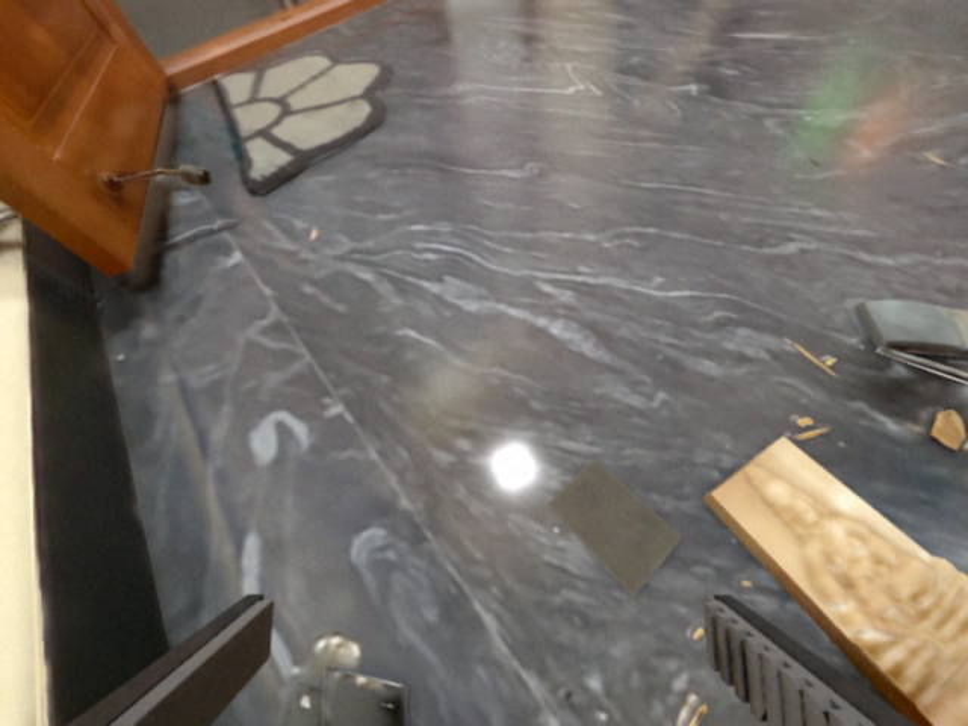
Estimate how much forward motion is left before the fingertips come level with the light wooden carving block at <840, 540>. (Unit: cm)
22.9 centimetres forward.

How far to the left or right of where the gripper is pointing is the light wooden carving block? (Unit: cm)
That's 29.0 centimetres to the right.

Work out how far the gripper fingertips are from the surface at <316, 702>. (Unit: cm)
Something like 35.9 centimetres.

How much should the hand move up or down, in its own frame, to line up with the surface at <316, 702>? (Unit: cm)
The up/down move of the end effector in its own frame that lines it up with the surface at <316, 702> is 20.0 centimetres down.

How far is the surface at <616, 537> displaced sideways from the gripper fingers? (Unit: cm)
Around 12.5 centimetres to the right.

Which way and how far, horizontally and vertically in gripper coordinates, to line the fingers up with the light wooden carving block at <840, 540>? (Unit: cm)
In the gripper's frame, pointing the fingers straight at the light wooden carving block at <840, 540> calls for a shift of 29.0 centimetres to the right and 5.8 centimetres down.

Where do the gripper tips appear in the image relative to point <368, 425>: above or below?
In the image, the gripper tips are below point <368, 425>.

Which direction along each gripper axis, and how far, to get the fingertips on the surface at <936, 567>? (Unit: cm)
The hand-frame displacement from the fingertips to the surface at <936, 567> is 35.0 centimetres to the right, 7.4 centimetres down and 21.6 centimetres forward.

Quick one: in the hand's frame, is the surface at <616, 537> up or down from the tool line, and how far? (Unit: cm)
The up/down move of the end effector in its own frame that lines it up with the surface at <616, 537> is 7.3 centimetres down.

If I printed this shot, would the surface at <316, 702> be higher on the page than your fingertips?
No.

